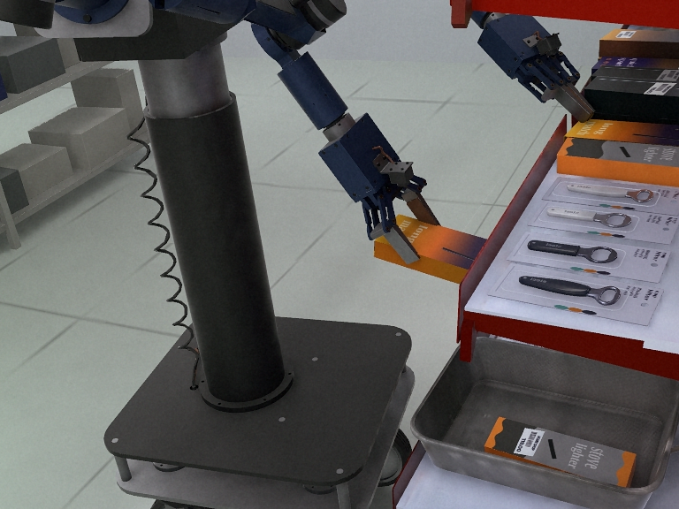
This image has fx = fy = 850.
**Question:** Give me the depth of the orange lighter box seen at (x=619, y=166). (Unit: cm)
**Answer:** 106.9

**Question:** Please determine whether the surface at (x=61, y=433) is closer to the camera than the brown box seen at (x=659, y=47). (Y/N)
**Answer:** N

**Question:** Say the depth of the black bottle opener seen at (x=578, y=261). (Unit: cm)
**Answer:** 91.2

